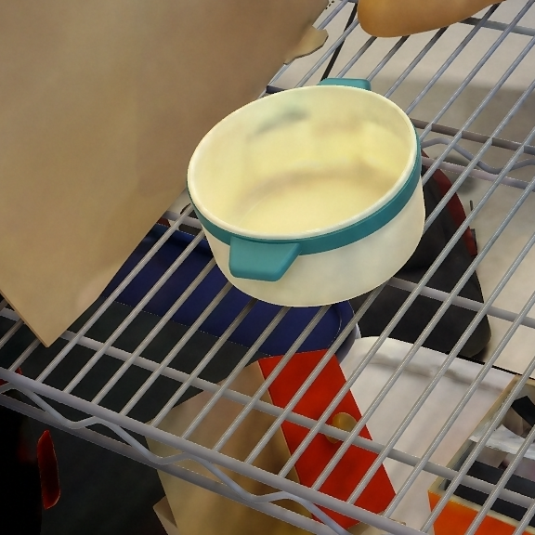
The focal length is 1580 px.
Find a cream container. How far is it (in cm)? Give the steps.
Position in the image: (345, 199)
Edge pixels: (204, 232), (421, 159)
Span in the image = sqrt((421 - 204)^2 + (232 - 159)^2) = 229 px
Actual span: about 11.9 cm
Distance from the camera = focal length * actual span / span in the image = 1580 * 11.9 / 229 = 82.1 cm
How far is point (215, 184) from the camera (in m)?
0.89
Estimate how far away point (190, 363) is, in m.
1.39
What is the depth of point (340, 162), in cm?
91.3
